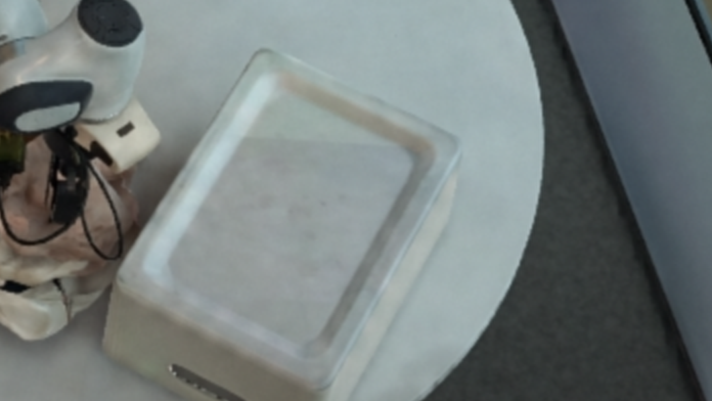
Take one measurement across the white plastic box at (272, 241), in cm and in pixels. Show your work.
Physical size ~ 29.4 cm
Endpoints: (170, 184), (396, 311)
Size in the image = sqrt((396 - 170)**2 + (311 - 184)**2) = 259 px
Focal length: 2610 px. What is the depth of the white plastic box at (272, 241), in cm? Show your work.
Distance from the camera = focal length * physical size / size in the image = 2610 * 29.4 / 259 = 296.3 cm
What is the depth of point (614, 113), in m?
3.982
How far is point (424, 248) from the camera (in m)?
2.966
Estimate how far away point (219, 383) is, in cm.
285.0
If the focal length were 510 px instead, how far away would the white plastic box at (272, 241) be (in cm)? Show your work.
Distance from the camera = focal length * physical size / size in the image = 510 * 29.4 / 259 = 57.9 cm
